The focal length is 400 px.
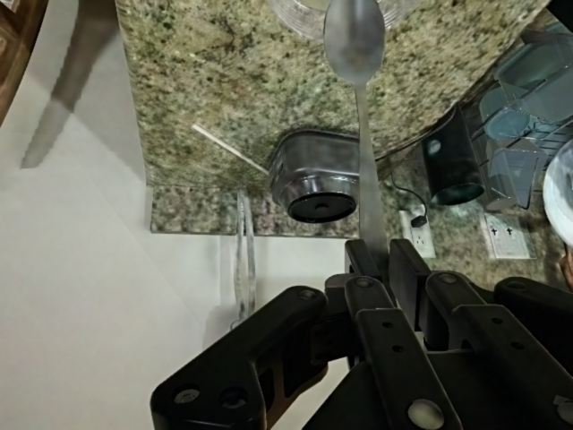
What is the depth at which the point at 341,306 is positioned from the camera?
0.122m

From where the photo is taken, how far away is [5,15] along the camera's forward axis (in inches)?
29.69

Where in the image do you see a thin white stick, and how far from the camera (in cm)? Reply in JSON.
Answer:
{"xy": [232, 149], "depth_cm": 71.9}

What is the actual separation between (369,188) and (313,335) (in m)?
0.086

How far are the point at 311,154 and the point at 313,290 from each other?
1.808 feet

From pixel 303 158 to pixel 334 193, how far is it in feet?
0.254

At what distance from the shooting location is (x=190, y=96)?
1.941 feet

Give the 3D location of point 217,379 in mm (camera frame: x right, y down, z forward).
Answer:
(-15, 35, 86)

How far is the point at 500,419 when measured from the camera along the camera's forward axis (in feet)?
0.246

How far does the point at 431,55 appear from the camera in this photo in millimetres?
545

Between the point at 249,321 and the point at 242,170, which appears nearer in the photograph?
the point at 249,321

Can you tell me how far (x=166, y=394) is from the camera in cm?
8.2

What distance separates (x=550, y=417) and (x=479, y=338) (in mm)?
24

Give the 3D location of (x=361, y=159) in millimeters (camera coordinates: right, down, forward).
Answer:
(35, -25, 185)

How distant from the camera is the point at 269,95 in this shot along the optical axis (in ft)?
1.967

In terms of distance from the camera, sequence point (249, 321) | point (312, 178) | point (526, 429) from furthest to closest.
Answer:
point (312, 178), point (249, 321), point (526, 429)

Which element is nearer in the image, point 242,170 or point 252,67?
point 252,67

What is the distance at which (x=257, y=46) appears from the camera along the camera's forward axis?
512mm
